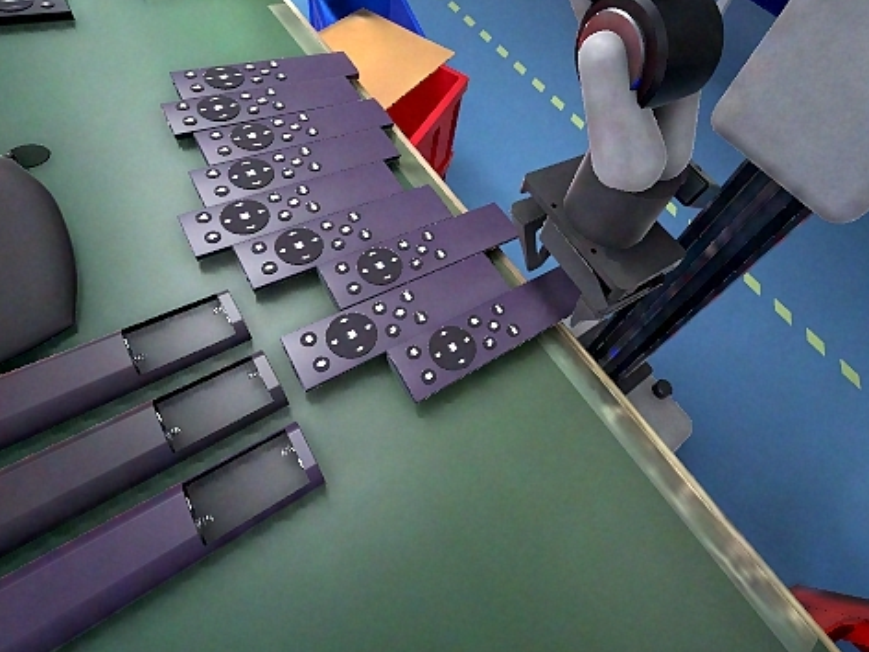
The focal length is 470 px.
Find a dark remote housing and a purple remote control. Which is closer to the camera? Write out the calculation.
Dark remote housing: pixel (162, 354), depth: about 29.6 cm
Purple remote control: pixel (448, 345), depth: about 33.3 cm
Compare the depths: 29.6 < 33.3
Closer to the camera: dark remote housing
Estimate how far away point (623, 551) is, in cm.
29.6
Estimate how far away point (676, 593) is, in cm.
28.9
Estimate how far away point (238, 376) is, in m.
0.299
